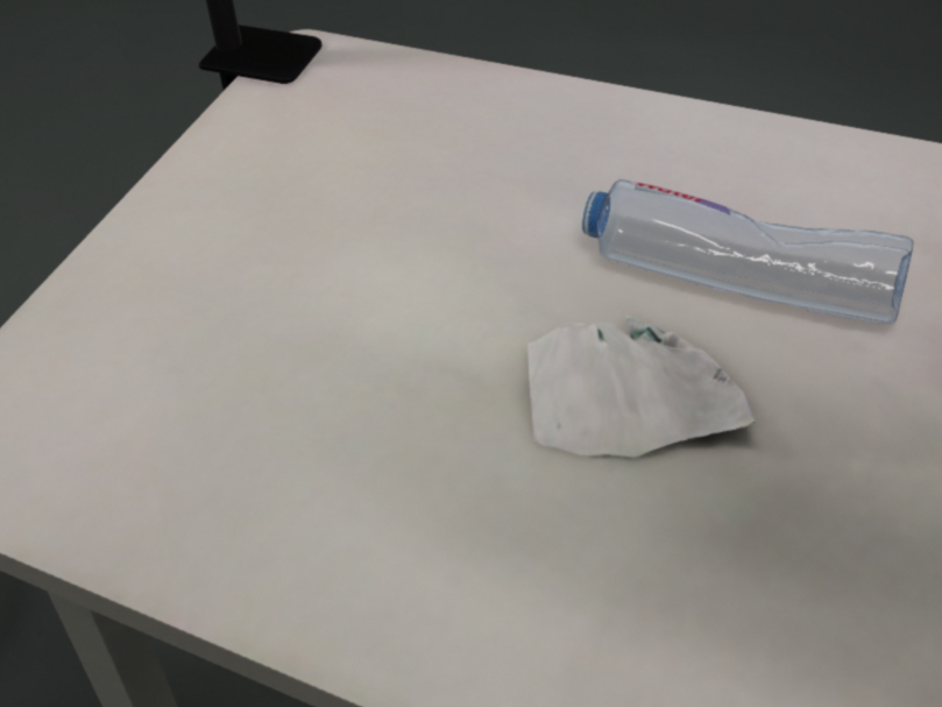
From the camera, how far is the crumpled white wrapper in millimetres? Leave out the unit. -> 784
How long is the clear plastic bottle seen at (634, 217) please in millimetres? Leave out the unit. -> 201
What's the depth of the clear plastic bottle seen at (634, 217) in this frame in millimetres? Leave out the unit. -> 867
In the real world, how wide is the crumpled white wrapper in millimetres? Leave out the unit. -> 125
Would you say the clear plastic bottle seen at (634, 217) is wider than 29 mm? -> Yes.
